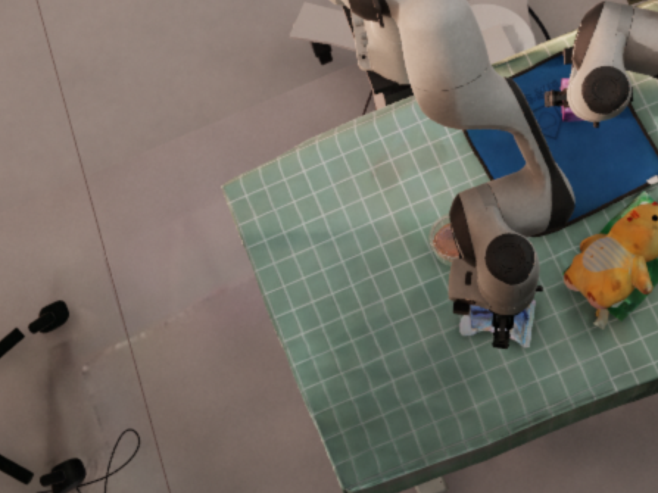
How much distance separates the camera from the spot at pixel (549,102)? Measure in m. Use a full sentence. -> The depth at the spot at pixel (549,102) is 2.01 meters.
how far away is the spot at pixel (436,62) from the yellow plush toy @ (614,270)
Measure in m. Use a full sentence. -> The vector from the yellow plush toy @ (614,270) to the spot at pixel (436,62) has a length of 0.61 meters.
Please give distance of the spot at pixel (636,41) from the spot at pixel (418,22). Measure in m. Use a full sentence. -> The distance from the spot at pixel (636,41) to the spot at pixel (418,22) is 0.42 meters.
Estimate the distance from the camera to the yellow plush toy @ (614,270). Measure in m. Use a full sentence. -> Relative to the camera, the yellow plush toy @ (614,270) sits at a depth of 1.98 meters.
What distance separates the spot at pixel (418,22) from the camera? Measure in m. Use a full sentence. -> The spot at pixel (418,22) lies at roughly 1.53 meters from the camera.
